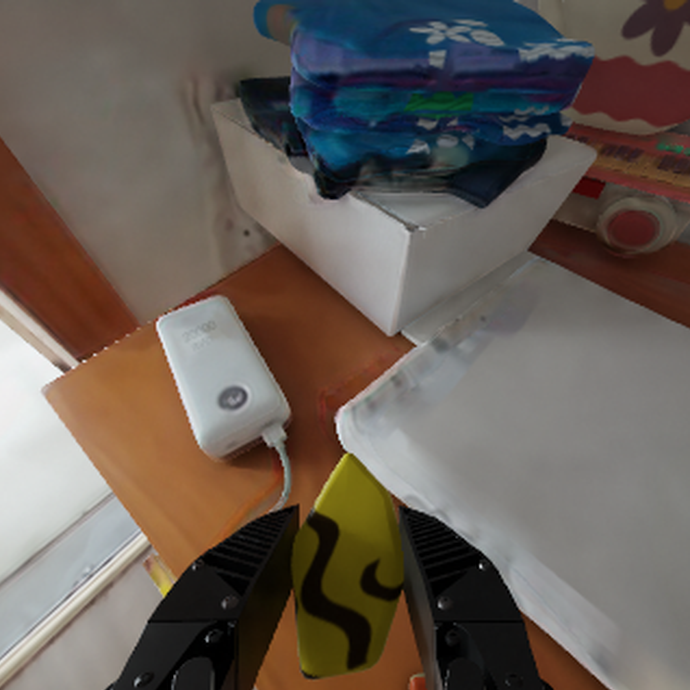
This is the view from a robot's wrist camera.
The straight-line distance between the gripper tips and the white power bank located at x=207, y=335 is 223 mm.
